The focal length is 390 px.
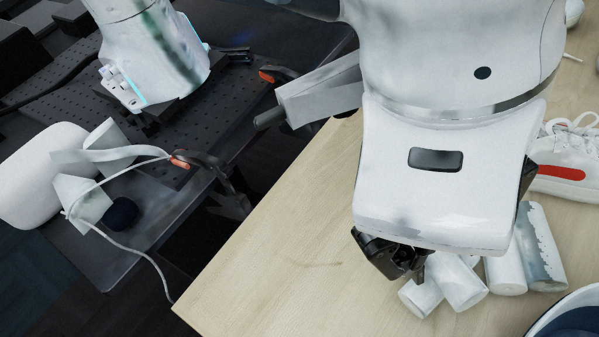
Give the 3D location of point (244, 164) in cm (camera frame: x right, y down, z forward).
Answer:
(-24.9, -2.0, 175.1)

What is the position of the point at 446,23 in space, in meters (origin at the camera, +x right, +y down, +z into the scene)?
(0.049, -0.049, 0.130)

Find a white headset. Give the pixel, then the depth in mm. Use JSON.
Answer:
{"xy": [31, 175], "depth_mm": 540}

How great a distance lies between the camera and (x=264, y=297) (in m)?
0.408

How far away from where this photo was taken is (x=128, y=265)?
503 mm

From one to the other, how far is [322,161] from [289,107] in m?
0.260

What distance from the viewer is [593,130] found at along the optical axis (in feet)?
1.299

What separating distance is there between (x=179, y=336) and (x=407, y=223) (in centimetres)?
135.5

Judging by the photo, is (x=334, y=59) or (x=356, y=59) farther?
(x=334, y=59)

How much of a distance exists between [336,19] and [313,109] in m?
0.084

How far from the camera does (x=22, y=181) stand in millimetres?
535

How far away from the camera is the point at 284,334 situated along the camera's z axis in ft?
1.244

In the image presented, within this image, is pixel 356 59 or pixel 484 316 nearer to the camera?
pixel 356 59

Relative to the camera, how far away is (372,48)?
166mm

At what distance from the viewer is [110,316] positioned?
141.9cm

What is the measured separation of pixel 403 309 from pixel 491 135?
25.9 centimetres

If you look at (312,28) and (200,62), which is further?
(312,28)

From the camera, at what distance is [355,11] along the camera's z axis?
163 millimetres
